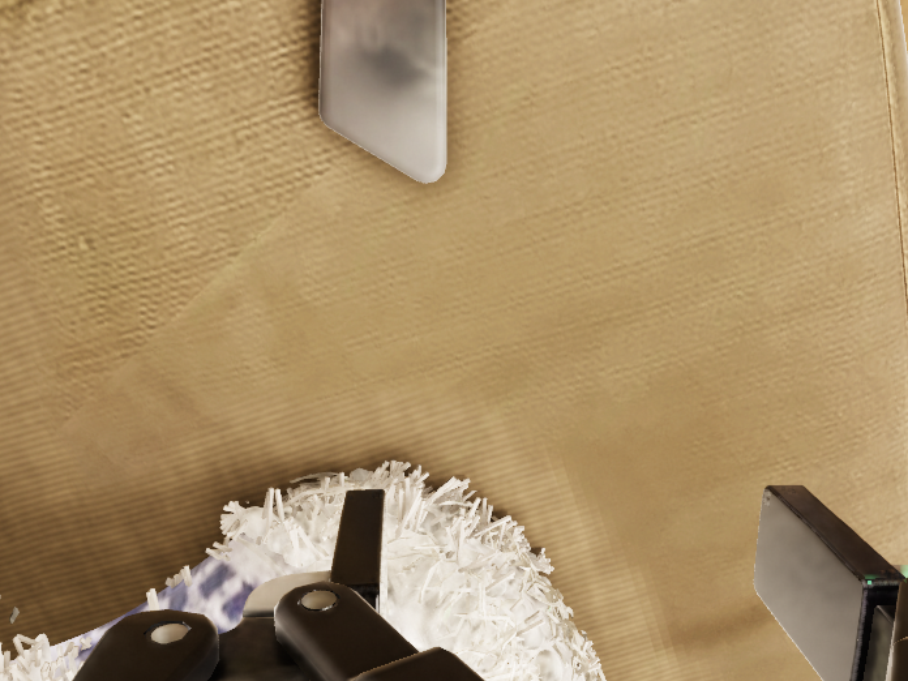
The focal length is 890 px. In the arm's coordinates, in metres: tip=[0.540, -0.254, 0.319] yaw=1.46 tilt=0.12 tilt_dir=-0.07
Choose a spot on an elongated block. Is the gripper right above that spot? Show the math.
Elongated block: at (381, 18)
Going straight down, the gripper lands at: (474, 232)
Offset right in the picture ≈ -0.037 m
Offset up in the picture ≈ 0.084 m
Picture right, in the arm's axes = (cos(yaw), sin(yaw)) = (cos(1.46), sin(1.46)) = (0.111, 0.994)
Picture up, in the arm's axes = (-sin(yaw), cos(yaw)) = (-0.994, 0.111)
Move = offset right · picture right + offset up · picture up = -0.037 · (0.111, 0.994) + 0.084 · (-0.994, 0.111) = (-0.088, -0.027) m
Goal = tip + move = (0.540, -0.254) + (-0.088, -0.027) = (0.452, -0.281) m
Distance to move = √((-0.088)² + (-0.027)²) = 0.092 m
Lined up (within 0.02 m)? 0.092 ≥ 0.02, so no
